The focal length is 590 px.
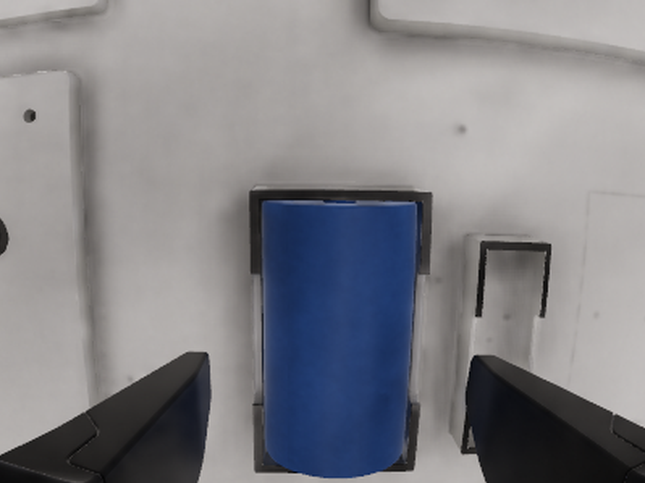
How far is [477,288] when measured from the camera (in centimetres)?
13.6

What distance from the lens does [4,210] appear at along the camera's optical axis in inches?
5.13

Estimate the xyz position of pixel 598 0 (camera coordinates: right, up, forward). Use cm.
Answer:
(6.7, 6.0, 12.7)

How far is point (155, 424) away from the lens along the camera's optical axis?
0.073 m

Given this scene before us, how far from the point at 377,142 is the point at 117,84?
0.065 metres

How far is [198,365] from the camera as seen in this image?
0.316 ft

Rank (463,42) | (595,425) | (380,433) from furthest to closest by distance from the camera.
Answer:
1. (463,42)
2. (380,433)
3. (595,425)

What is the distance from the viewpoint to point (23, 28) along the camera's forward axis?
0.436 ft

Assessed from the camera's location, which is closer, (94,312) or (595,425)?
(595,425)

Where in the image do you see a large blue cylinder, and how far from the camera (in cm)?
[338,306], 11.3 cm

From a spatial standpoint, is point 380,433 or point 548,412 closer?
point 548,412

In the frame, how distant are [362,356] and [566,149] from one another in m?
0.079

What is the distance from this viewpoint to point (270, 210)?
11.9 centimetres

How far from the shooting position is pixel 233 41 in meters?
0.137

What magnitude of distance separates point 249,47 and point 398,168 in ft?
0.152

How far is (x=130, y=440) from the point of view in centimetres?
6.5

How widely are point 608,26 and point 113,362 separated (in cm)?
15.2

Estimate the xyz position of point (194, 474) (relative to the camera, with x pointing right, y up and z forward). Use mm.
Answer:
(-21, -39, 91)
